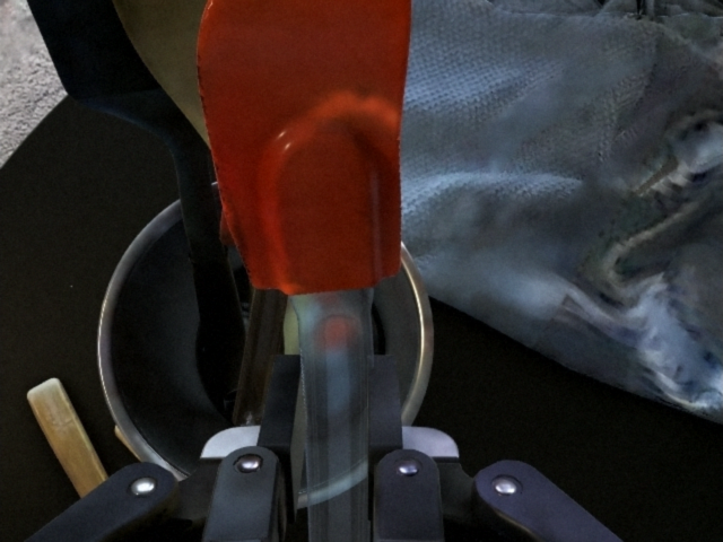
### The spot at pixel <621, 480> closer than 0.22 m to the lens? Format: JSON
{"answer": false}

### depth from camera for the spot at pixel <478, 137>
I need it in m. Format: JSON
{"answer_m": 0.441}

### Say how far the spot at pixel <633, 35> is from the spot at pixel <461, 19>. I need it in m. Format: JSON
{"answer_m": 0.119}

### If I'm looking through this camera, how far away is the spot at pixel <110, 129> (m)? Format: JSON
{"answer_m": 0.450}

